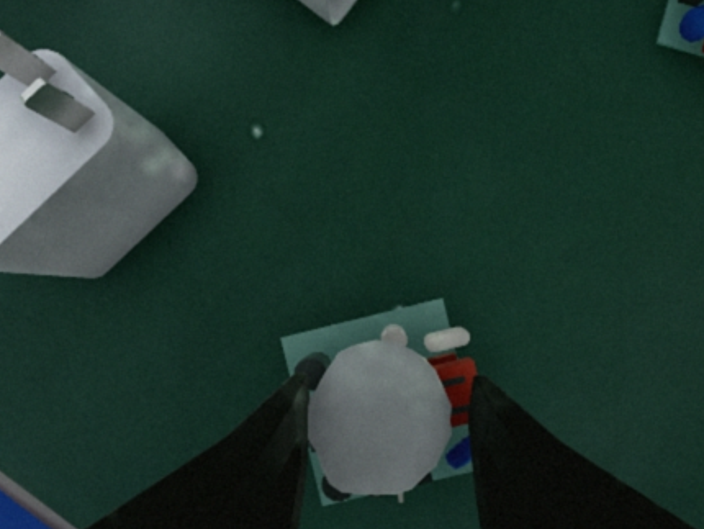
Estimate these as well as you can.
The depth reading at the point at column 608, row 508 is 6 cm.
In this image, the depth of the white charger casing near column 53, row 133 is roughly 12 cm.
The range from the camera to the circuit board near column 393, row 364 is 11 cm.
